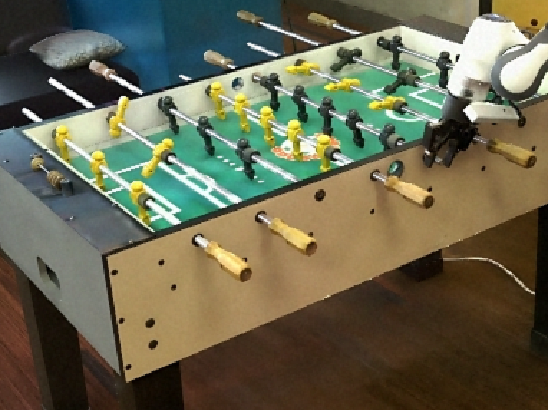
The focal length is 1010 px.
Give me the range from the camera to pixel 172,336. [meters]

2.04 m

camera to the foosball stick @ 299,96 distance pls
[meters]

2.62 m

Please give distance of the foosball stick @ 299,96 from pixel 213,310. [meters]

0.77 m

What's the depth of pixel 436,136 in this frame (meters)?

2.22 m

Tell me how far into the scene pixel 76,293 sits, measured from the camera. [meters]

2.11 m

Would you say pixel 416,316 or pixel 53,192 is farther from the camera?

pixel 416,316

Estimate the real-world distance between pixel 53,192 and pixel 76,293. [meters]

0.22 m

